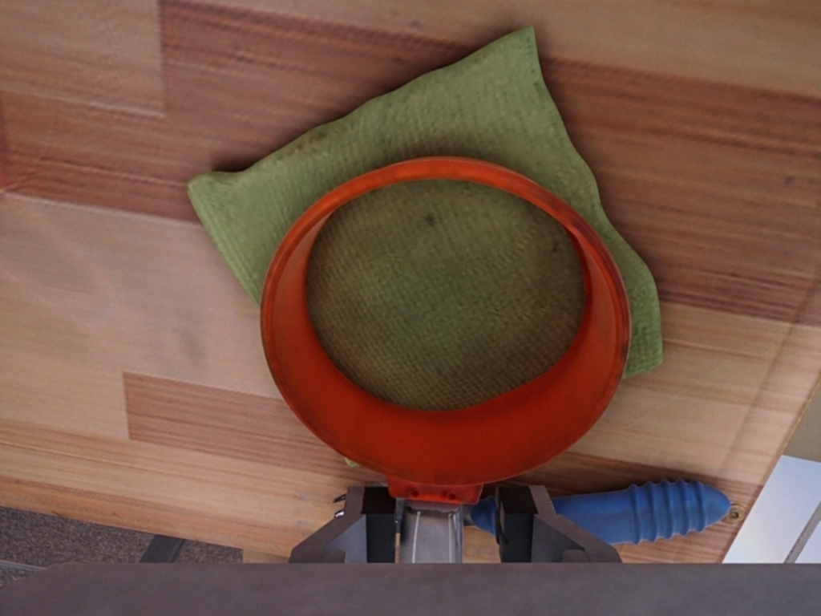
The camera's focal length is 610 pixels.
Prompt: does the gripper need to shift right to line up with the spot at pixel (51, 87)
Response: No.

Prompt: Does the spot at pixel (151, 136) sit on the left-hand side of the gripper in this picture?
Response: Yes.

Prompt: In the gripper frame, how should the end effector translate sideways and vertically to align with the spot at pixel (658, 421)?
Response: Right: 6.9 cm, then up: 2.2 cm.

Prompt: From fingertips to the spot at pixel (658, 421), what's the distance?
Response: 7.3 cm.

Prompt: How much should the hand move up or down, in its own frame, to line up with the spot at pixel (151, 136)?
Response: Up: 11.0 cm.

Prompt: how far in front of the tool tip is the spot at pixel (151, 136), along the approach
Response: 0.9 cm.

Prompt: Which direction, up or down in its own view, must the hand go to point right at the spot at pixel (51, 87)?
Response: Up.

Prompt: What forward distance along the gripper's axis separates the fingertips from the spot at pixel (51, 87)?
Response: 0.9 cm.

